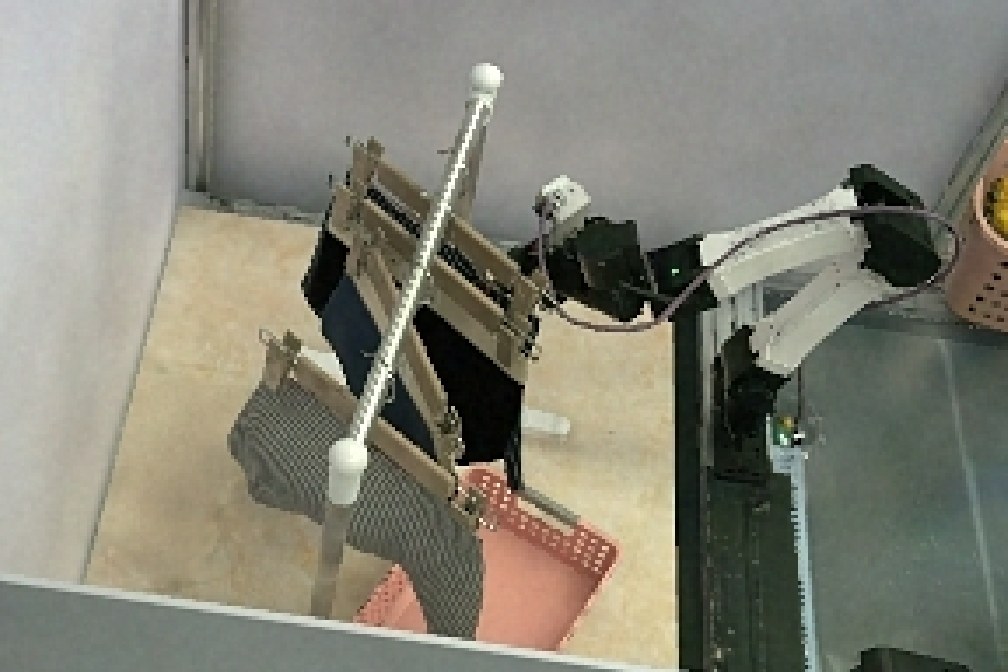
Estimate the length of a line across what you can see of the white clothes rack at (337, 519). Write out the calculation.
Real size ≈ 53.7 cm
Opposite edges: (311, 589), (493, 66)
Size in the image = √((493 − 311)² + (589 − 66)²) = 554 px
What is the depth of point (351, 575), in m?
1.759
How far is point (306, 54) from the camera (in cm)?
192.9
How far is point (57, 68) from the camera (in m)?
1.210
